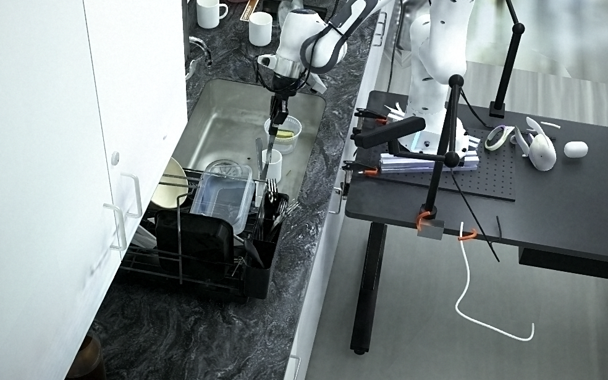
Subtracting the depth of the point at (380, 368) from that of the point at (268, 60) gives -0.67m.
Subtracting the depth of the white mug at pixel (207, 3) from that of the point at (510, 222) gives -0.42m.
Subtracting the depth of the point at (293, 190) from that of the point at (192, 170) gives -0.40m.
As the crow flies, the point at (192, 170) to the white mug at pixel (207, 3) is 0.96m.
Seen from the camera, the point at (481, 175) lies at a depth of 2.56m.
